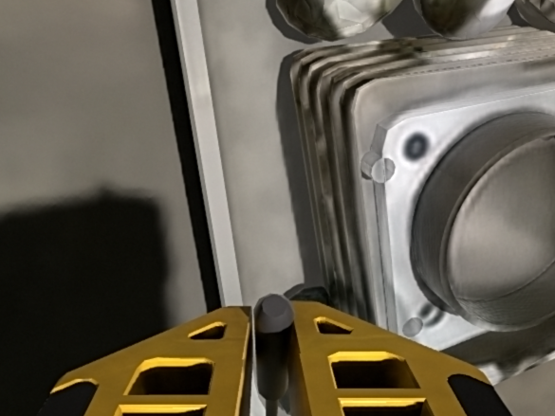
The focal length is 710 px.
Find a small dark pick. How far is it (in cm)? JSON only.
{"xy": [276, 310], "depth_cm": 11.3}
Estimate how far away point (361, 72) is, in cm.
23.7
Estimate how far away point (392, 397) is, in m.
0.093
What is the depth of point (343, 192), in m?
0.254
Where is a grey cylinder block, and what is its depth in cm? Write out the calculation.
Position in the image: (495, 234)
Opposite edges: (461, 39), (500, 381)
Size in pixels = sqrt((500 - 461)^2 + (381 - 39)^2) = 344 px
Real size: about 13.2 cm
Distance from the camera = focal length * real size / size in pixels = 710 * 13.2 / 344 = 27.2 cm
